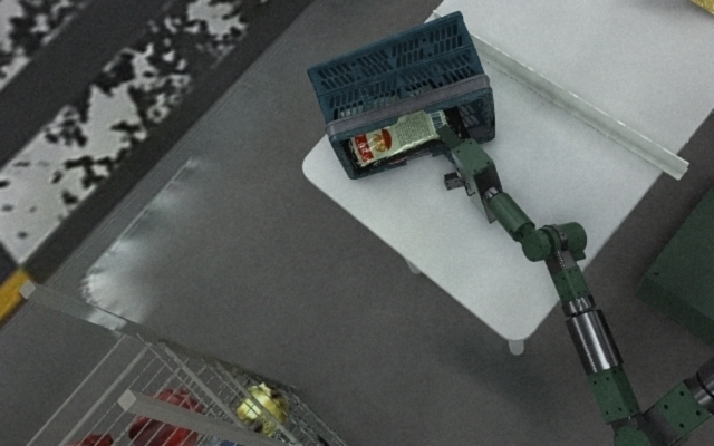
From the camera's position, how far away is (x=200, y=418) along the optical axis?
37.80 inches

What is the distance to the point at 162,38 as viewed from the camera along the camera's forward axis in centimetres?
266.4

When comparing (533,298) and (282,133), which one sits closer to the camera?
(533,298)

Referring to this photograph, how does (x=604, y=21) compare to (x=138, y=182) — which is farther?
(x=138, y=182)

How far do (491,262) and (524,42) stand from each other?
0.477m

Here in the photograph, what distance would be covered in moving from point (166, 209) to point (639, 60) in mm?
1634

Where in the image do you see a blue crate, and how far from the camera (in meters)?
(424, 54), 1.204 meters

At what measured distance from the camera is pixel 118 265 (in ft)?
7.682

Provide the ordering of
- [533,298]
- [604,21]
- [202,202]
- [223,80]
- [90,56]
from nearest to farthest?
[533,298] → [604,21] → [202,202] → [223,80] → [90,56]

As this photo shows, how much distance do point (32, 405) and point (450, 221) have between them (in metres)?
1.668

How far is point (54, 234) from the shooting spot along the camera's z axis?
2.452 m

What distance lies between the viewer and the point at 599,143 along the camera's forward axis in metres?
1.281

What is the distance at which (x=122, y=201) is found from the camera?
243.4 cm

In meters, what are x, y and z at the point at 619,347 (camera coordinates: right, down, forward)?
(0.725, 0.343, 1.871)

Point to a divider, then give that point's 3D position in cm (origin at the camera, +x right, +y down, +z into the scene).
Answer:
(538,80), at (35.6, -27.9, 133.0)

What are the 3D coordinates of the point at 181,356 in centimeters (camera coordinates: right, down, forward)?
(-56.2, 42.6, 216.7)

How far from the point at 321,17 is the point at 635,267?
140.9cm

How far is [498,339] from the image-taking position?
6.413ft

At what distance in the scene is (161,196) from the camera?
7.879 feet
